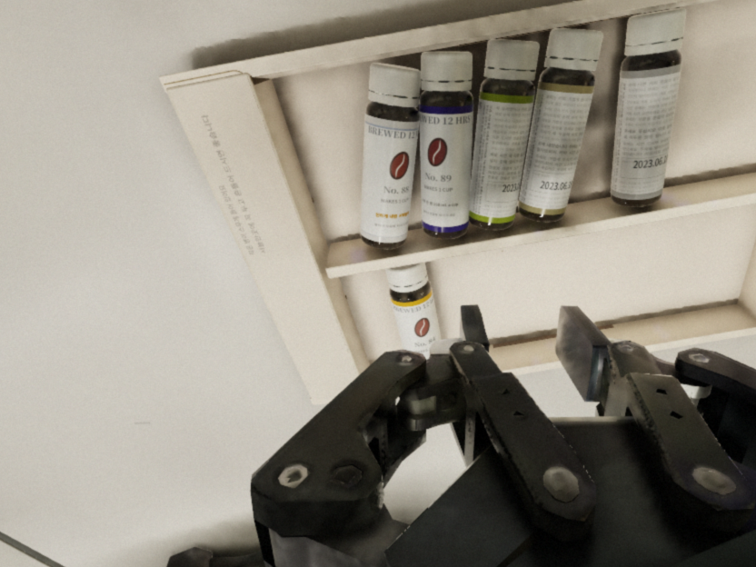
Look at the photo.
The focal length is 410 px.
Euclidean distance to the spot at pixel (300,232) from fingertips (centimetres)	10.7
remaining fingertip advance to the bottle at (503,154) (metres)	0.038
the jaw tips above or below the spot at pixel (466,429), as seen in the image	above
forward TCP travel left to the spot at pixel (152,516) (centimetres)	10.8
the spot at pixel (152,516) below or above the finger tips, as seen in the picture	below
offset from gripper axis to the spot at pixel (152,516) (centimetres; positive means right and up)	(-27.0, -22.1)
